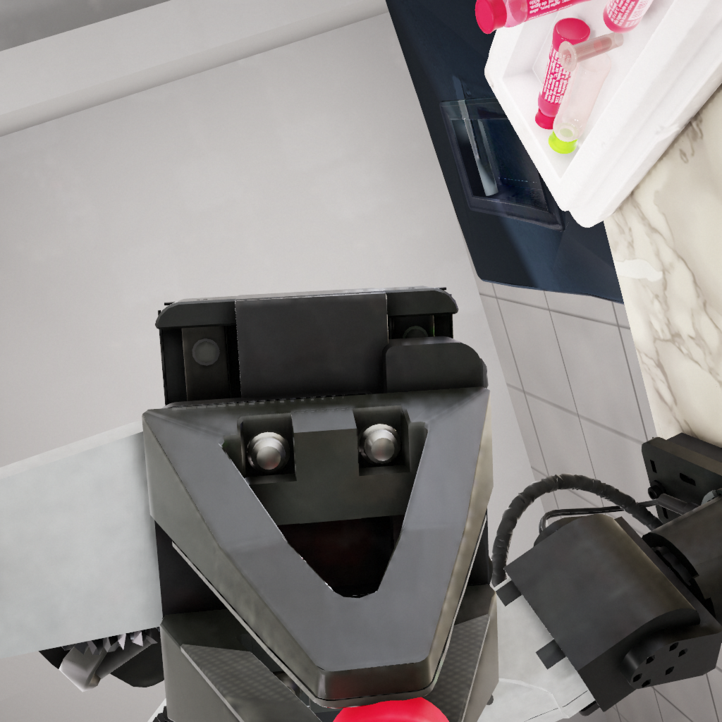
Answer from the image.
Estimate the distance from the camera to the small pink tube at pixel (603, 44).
42.7 centimeters
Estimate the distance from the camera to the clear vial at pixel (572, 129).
48.1 centimeters
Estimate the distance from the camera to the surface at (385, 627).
10.3 centimeters
